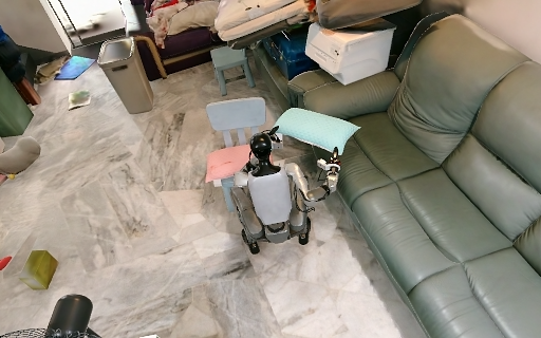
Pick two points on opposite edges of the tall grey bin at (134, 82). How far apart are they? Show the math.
Actual size ~ 31.0 cm
Opposite edges: (117, 94), (146, 76)
Size in pixels = sqrt((146 - 117)**2 + (94 - 76)**2) = 34 px
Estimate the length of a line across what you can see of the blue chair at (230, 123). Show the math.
Actual size ~ 35.9 cm
Opposite edges: (211, 126), (266, 118)
Size in pixels = sqrt((266 - 211)**2 + (126 - 118)**2) = 56 px
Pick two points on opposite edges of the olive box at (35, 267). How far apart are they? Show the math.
Actual size ~ 18.2 cm
Opposite edges: (25, 263), (52, 276)
Size in pixels = sqrt((52 - 25)**2 + (276 - 263)**2) = 30 px
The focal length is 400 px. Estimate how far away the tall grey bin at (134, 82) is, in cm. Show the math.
Distance = focal length * actual size / size in pixels = 400 * 31.0 / 34 = 364.7 cm
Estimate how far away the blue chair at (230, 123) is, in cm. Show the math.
Distance = focal length * actual size / size in pixels = 400 * 35.9 / 56 = 256.4 cm
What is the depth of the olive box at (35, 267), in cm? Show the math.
Distance = focal length * actual size / size in pixels = 400 * 18.2 / 30 = 242.7 cm
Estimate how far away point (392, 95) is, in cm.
255.1
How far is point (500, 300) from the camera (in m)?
1.69
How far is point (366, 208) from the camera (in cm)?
210.2
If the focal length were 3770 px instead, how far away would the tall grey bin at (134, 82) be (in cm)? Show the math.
Distance = focal length * actual size / size in pixels = 3770 * 31.0 / 34 = 3437.4 cm
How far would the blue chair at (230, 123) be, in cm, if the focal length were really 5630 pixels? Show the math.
Distance = focal length * actual size / size in pixels = 5630 * 35.9 / 56 = 3609.2 cm
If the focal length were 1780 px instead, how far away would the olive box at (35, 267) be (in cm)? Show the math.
Distance = focal length * actual size / size in pixels = 1780 * 18.2 / 30 = 1079.9 cm
